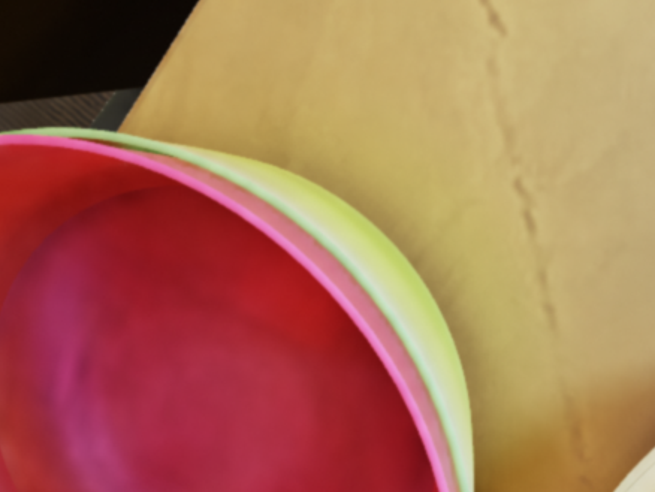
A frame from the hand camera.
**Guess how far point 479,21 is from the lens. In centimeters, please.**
The depth is 19.8 centimeters.

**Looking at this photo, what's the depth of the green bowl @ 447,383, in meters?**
Roughly 0.172 meters.

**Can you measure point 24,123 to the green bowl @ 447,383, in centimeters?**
Straight line: 98.5 centimeters.

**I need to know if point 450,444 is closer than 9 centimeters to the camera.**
No.

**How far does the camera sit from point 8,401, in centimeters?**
Its depth is about 22.9 centimeters.

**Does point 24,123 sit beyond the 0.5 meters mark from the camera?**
Yes.

